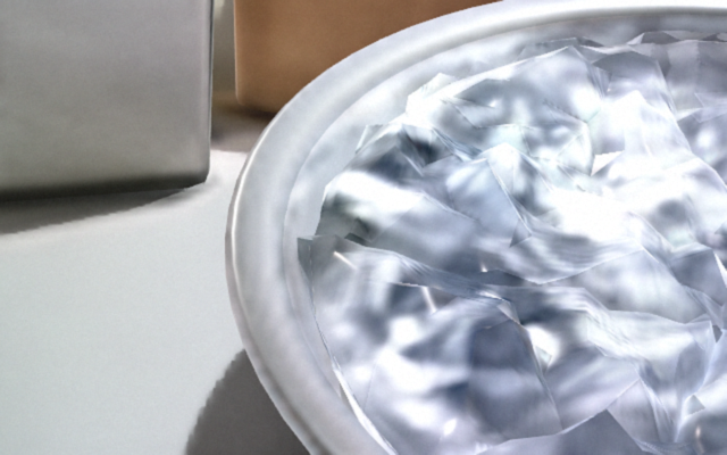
<question>Out of pixel [481, 27] and pixel [548, 249], which is closer in?</question>
<answer>pixel [548, 249]</answer>
<question>Order pixel [458, 134] and pixel [717, 366] by distance to the camera: which is closest?</question>
<answer>pixel [717, 366]</answer>
<question>depth of pixel [203, 25]
(in inches)</question>
<answer>16.7</answer>
<question>What is the depth value of pixel [337, 126]? (in inches)</question>
<answer>14.1</answer>
<question>Would you say pixel [498, 184] lies more than 30 inches from where the camera is? Write 1 for yes and 0 for no.</question>
<answer>0</answer>
<question>Pixel [203, 25] to pixel [548, 249], how far? (in inches)</question>
<answer>5.5</answer>
<question>how far pixel [498, 184] from pixel [717, 366]
(in inches)</question>
<answer>2.5</answer>
